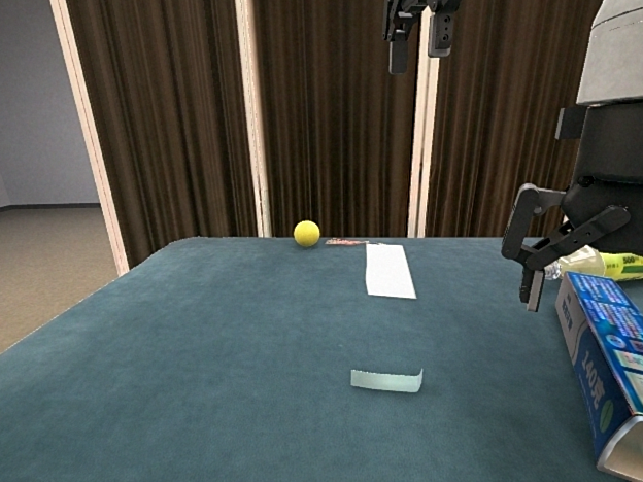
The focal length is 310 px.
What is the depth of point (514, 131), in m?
0.995
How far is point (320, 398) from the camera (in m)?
0.277
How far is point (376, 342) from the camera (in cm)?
34.6
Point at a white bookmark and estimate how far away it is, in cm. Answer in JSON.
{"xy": [387, 276], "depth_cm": 49.4}
